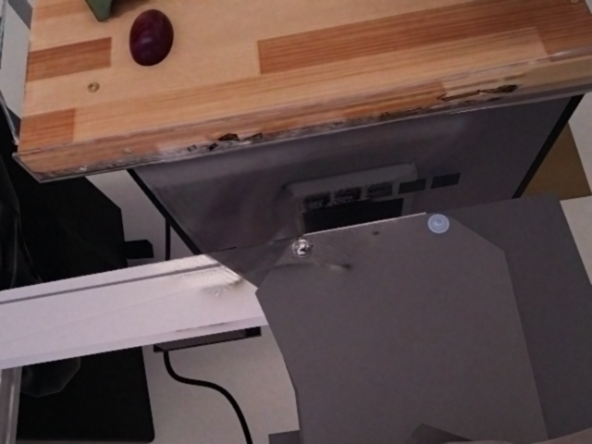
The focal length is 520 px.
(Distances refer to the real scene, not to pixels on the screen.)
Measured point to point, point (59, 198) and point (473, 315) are 625 millimetres apart.
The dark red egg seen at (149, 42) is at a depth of 367 millimetres.
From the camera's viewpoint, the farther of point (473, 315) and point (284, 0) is point (284, 0).
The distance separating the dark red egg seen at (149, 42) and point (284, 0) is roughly 102 millimetres.
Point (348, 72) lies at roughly 352 millimetres from the camera.
